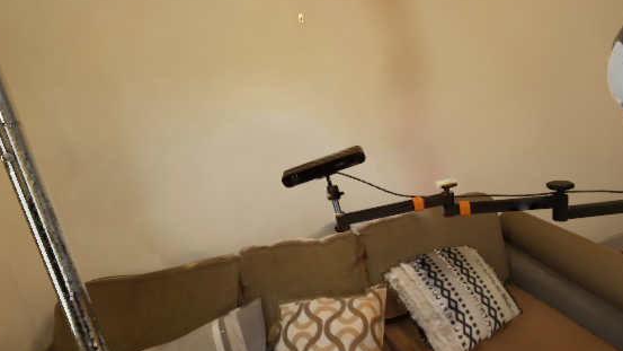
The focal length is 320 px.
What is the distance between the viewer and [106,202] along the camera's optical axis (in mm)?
1571

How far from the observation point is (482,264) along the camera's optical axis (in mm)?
1319

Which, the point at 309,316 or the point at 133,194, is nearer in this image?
the point at 309,316

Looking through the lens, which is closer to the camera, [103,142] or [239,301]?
[239,301]

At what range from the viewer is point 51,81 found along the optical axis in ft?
4.778

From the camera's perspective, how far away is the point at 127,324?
1.250m

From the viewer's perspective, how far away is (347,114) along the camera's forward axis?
174.5 centimetres

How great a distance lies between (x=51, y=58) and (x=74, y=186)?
1.859 ft

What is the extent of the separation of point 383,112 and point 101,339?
1.648 meters

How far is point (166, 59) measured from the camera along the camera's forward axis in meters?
1.532

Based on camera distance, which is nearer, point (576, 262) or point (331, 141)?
point (576, 262)

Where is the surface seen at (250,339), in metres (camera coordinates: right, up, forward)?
(-0.221, -0.601, 1.161)

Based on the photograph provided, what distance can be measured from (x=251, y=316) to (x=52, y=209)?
99.2 centimetres

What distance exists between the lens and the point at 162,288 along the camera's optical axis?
1.323 metres

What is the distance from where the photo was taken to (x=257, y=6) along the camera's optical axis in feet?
5.169

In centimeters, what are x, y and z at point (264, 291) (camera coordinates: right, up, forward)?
(-20.1, -50.1, 136.6)

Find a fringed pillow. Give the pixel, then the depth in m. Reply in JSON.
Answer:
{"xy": [455, 277], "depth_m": 1.248}

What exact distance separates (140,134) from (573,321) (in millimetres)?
2051
